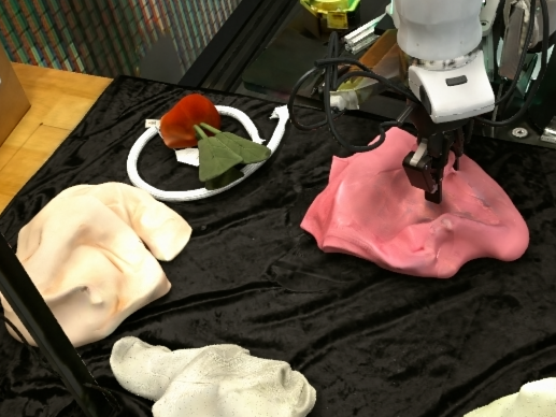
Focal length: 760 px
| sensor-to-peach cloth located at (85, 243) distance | 92.8 centimeters |
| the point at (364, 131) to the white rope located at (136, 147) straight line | 33.7 centimeters |
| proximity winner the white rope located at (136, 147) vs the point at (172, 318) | The point at (172, 318) |
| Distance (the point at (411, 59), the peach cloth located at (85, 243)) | 44.7 centimeters |
